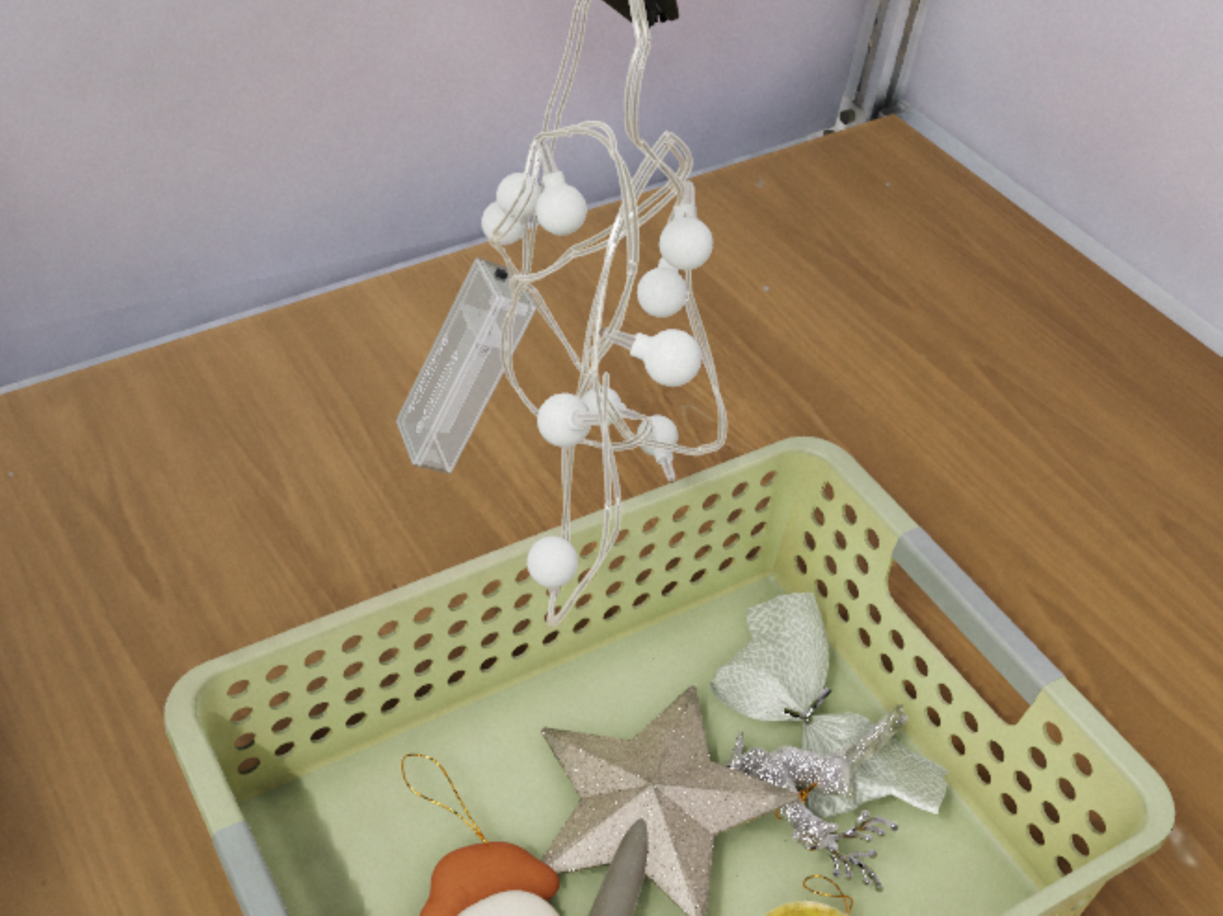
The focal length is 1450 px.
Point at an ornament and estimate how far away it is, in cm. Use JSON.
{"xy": [794, 654], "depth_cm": 61.6}
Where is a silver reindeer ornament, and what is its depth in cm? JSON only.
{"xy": [790, 764], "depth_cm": 57.3}
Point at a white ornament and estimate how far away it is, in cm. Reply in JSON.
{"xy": [532, 879], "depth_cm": 53.4}
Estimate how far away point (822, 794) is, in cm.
57.2
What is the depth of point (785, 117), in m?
1.01
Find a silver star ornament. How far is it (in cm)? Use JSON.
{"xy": [625, 812], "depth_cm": 55.4}
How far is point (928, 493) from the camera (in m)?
0.71
